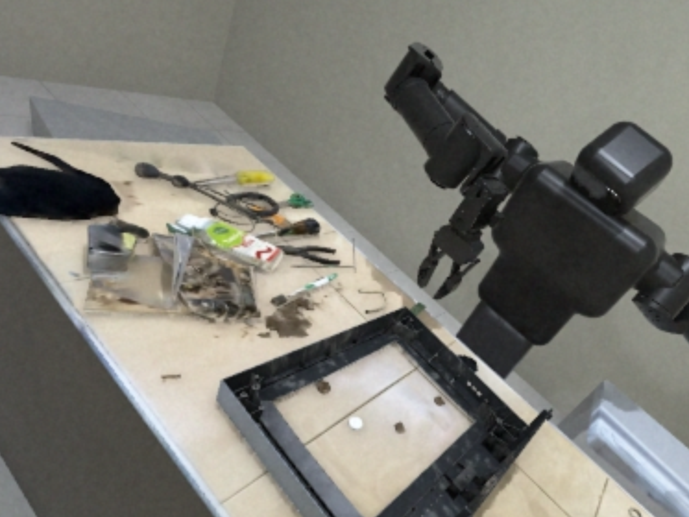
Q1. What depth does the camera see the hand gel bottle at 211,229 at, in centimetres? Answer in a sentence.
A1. Seen from the camera, the hand gel bottle at 211,229 lies at a depth of 86.5 centimetres.

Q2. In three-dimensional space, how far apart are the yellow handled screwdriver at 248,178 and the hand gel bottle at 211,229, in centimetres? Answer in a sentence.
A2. The distance separating the yellow handled screwdriver at 248,178 and the hand gel bottle at 211,229 is roughly 25.8 centimetres.

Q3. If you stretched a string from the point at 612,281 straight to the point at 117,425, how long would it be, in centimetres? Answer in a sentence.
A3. The point at 612,281 and the point at 117,425 sit about 90.6 centimetres from each other.

